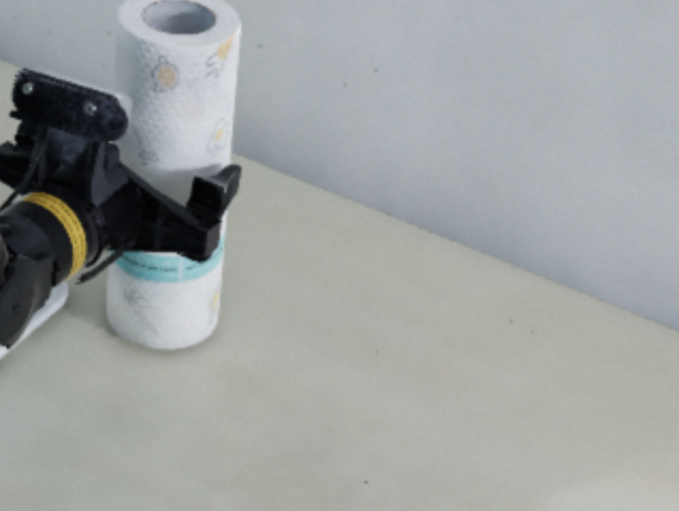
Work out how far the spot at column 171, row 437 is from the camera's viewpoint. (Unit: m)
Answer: 1.30
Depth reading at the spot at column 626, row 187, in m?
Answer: 1.42
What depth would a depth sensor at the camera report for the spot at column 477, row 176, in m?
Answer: 1.49
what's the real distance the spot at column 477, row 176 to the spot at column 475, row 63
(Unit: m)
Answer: 0.09
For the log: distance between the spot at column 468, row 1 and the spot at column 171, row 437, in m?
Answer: 0.38
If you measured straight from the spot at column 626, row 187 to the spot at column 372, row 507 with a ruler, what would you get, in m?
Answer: 0.32
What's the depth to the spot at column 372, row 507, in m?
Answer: 1.27
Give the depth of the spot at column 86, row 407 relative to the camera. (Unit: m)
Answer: 1.32
